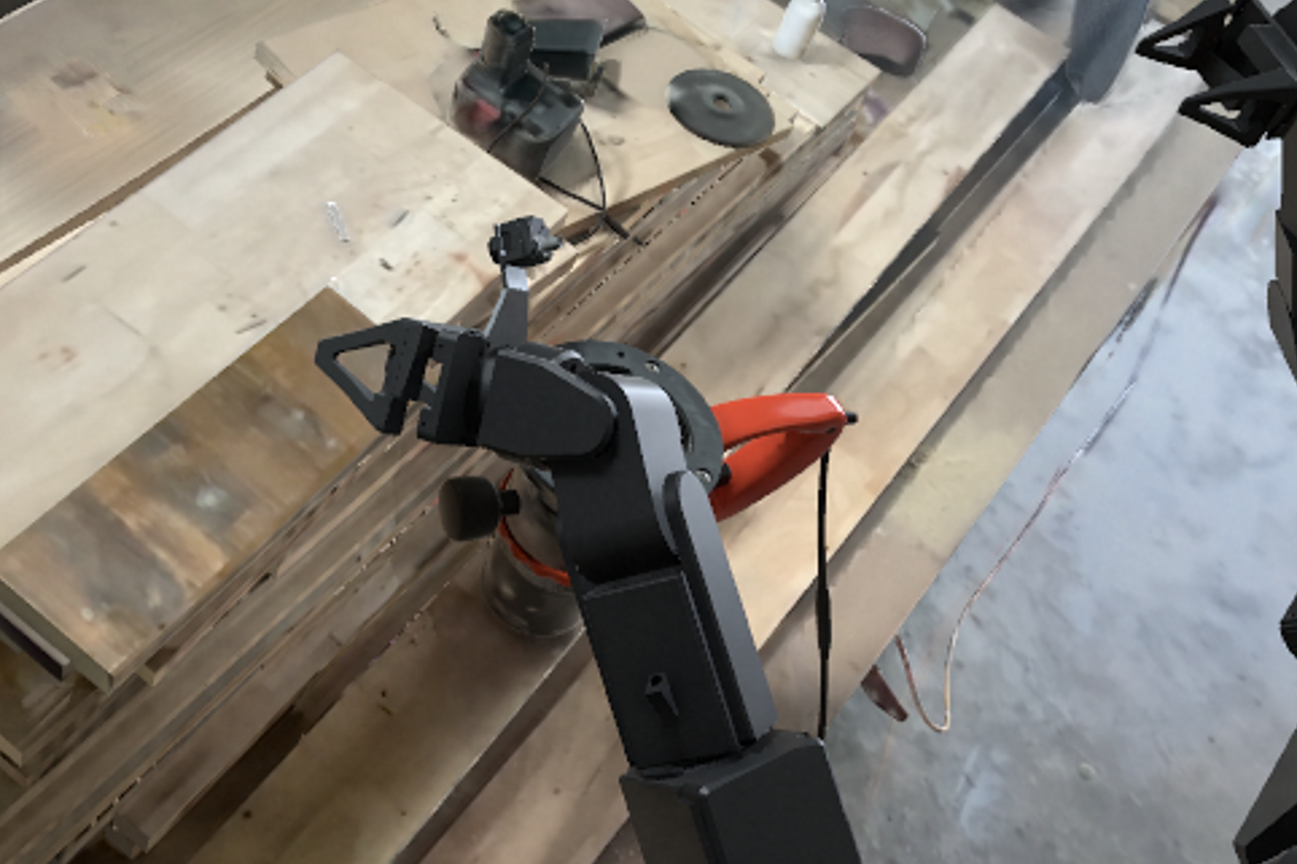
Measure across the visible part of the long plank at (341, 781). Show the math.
Actual size: about 10.9 cm
Opposite edges: (301, 743), (408, 843)
Size in the image = sqrt((408 - 301)^2 + (843 - 743)^2) = 146 px
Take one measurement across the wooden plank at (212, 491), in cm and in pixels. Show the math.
Actual size: about 10.4 cm
Opposite edges: (153, 427), (266, 549)
Size in the image = sqrt((266 - 153)^2 + (549 - 427)^2) = 166 px
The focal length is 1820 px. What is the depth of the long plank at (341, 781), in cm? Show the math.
Depth = focal length * actual size / size in the image = 1820 * 10.9 / 146 = 135.9 cm
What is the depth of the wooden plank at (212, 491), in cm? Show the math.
Depth = focal length * actual size / size in the image = 1820 * 10.4 / 166 = 114.0 cm
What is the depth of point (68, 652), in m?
1.032
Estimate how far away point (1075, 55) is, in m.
2.275
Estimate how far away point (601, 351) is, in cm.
139.3
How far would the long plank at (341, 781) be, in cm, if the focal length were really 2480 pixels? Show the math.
Depth = focal length * actual size / size in the image = 2480 * 10.9 / 146 = 185.2 cm
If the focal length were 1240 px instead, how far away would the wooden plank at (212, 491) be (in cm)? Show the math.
Depth = focal length * actual size / size in the image = 1240 * 10.4 / 166 = 77.7 cm
